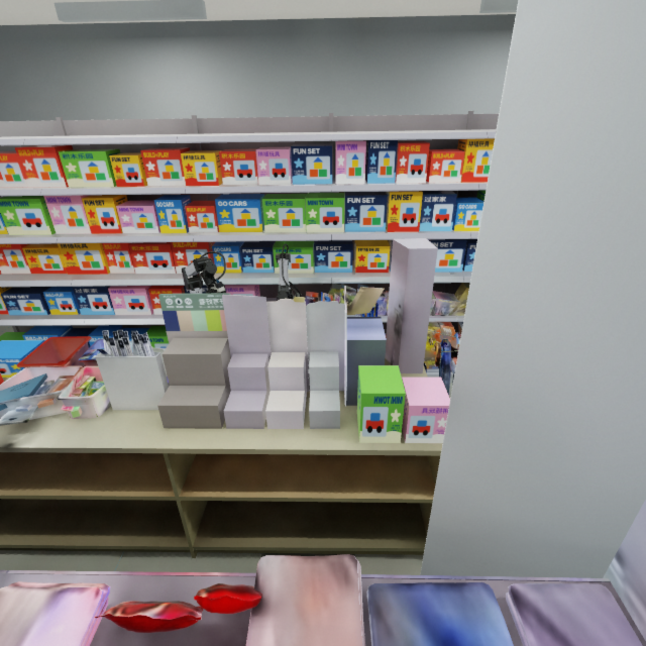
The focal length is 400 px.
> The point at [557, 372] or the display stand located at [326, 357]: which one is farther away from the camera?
the display stand located at [326, 357]
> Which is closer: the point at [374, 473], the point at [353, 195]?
the point at [374, 473]
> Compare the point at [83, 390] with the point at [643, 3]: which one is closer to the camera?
the point at [643, 3]
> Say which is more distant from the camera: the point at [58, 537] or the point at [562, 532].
the point at [58, 537]
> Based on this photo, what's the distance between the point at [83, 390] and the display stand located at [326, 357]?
1.17 m
